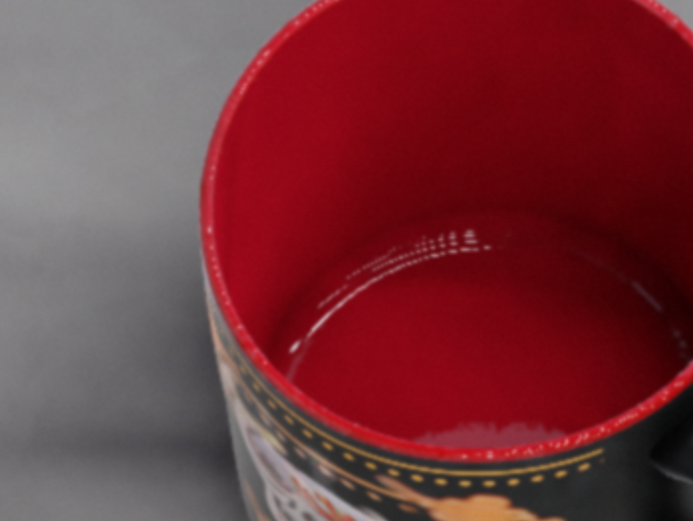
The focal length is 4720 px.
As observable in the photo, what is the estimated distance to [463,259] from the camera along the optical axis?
96.7 centimetres

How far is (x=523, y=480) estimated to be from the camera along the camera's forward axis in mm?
841

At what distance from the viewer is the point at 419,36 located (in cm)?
89.9

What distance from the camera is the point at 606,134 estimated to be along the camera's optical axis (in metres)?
0.92

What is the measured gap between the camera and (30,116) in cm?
99.5

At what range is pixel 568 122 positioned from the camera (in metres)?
0.93

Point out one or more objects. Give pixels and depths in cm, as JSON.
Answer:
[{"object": "black mug", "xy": [582, 386], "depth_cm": 95.3}]

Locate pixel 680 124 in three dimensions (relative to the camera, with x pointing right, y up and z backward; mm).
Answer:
(63, 26, -898)

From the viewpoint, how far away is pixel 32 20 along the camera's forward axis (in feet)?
3.30

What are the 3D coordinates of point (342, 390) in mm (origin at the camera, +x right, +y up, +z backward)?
(-1, -26, -955)

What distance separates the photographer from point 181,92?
39.20 inches

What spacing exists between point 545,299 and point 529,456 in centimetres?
13.3
